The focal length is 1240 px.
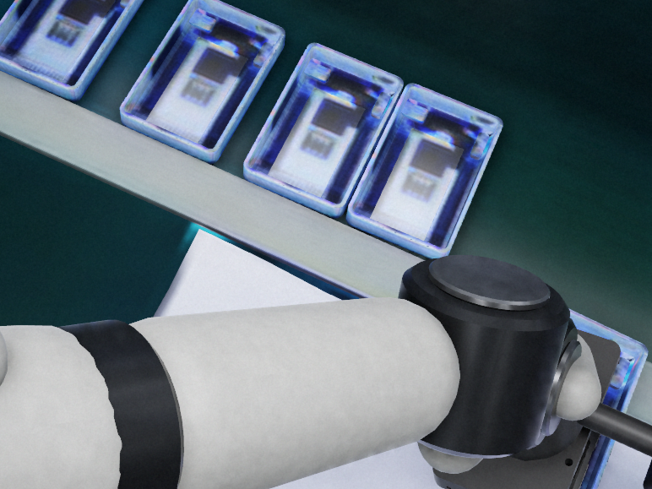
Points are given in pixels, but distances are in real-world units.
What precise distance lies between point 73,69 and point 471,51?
0.28 meters

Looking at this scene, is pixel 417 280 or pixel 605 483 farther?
pixel 605 483

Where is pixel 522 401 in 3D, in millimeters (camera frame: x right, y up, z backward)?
(71, -57, -448)

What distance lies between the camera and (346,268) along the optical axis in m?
0.79

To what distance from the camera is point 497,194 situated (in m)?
0.84

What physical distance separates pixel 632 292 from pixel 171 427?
0.52 meters

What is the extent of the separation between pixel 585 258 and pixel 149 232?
0.940ft

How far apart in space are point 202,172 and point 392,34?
0.593ft

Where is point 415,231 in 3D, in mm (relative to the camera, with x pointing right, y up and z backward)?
(59, 8, -815)

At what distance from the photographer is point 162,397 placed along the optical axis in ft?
1.15

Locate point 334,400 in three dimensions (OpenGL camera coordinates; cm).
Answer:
(0.3, -4.9, -39.2)

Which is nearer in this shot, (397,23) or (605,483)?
(605,483)

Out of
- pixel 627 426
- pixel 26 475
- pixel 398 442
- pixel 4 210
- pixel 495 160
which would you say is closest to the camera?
pixel 26 475

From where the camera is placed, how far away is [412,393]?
0.41 meters

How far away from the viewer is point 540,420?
1.525 ft

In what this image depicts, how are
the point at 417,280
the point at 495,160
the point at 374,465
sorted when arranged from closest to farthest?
the point at 417,280
the point at 374,465
the point at 495,160

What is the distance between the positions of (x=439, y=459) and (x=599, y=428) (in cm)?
14.5

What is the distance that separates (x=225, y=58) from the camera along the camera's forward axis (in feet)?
2.83

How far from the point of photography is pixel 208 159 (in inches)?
32.21

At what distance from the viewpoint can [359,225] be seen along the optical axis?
806 millimetres

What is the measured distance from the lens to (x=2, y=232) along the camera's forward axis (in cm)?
78.9

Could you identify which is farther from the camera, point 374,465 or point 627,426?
point 374,465

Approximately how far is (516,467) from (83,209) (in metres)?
0.34
